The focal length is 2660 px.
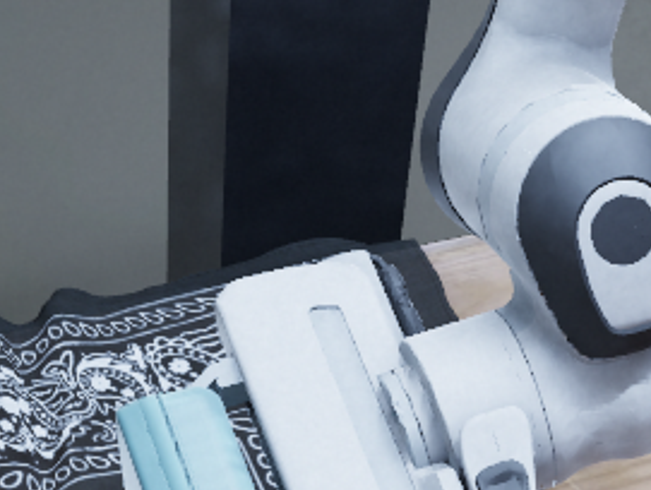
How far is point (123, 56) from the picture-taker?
9.230 feet

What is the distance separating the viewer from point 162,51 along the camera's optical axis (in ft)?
9.25

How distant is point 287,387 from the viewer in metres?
1.24

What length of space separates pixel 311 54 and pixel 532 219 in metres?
0.62

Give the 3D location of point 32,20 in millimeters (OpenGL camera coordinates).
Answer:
(-310, 238, -2837)

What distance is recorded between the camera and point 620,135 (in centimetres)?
118.3

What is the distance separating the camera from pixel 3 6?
9.342ft

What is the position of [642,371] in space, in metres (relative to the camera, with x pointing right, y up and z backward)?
(0.146, -0.058, -1.217)

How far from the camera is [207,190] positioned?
1.93 meters

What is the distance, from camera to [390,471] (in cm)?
121.9

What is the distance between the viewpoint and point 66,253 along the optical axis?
2.65 meters

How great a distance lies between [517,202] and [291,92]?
0.64 m

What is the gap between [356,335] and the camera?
1.25 meters

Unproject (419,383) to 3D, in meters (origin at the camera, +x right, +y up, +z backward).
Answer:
(0.043, -0.064, -1.226)
